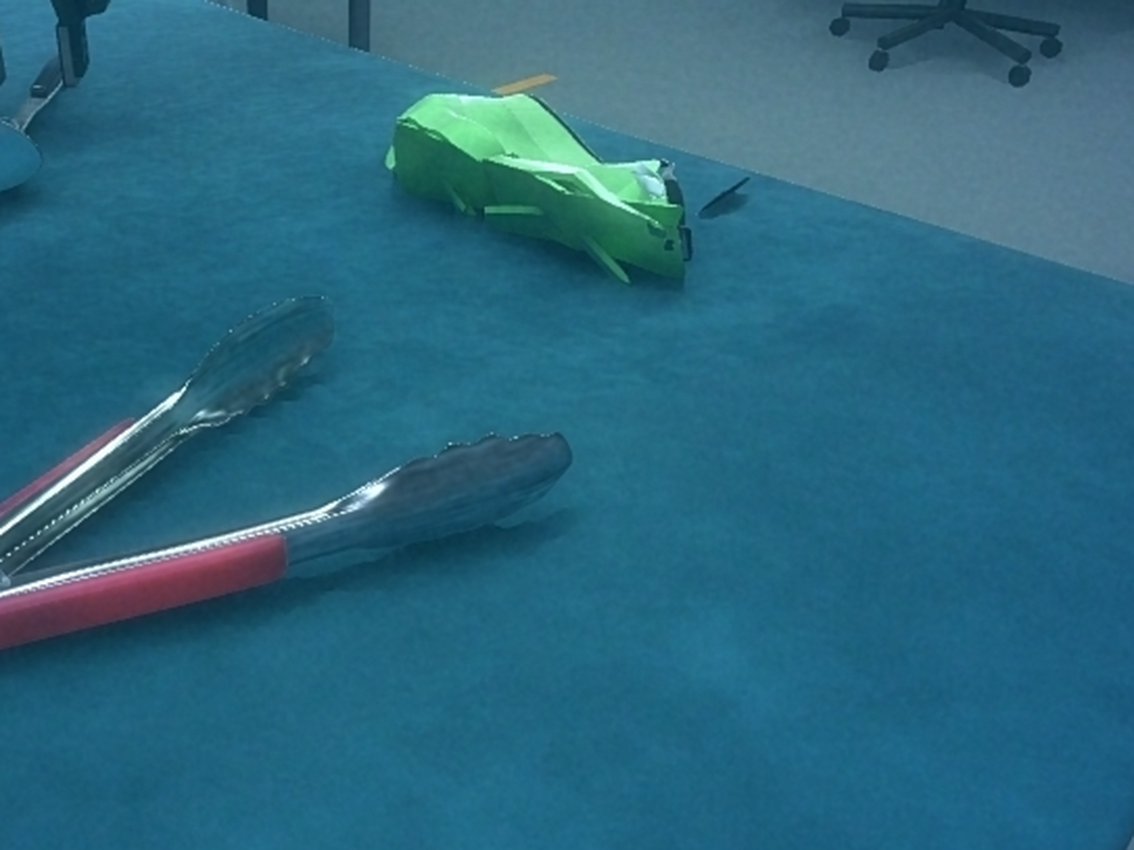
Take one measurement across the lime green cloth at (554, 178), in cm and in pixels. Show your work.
Physical size ≈ 16.2 cm
Opposite edges: (401, 116), (691, 235)
Apparent size = √((691 − 401)² + (235 − 116)²) = 313 px
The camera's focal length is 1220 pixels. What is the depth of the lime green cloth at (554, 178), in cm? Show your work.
Depth = focal length × physical size ÷ apparent size = 1220 × 16.2 ÷ 313 = 63.1 cm
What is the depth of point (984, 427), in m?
0.471
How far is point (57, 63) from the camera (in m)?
0.784
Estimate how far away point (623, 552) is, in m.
0.401
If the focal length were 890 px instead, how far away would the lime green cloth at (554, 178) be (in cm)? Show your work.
Depth = focal length × physical size ÷ apparent size = 890 × 16.2 ÷ 313 = 46.1 cm
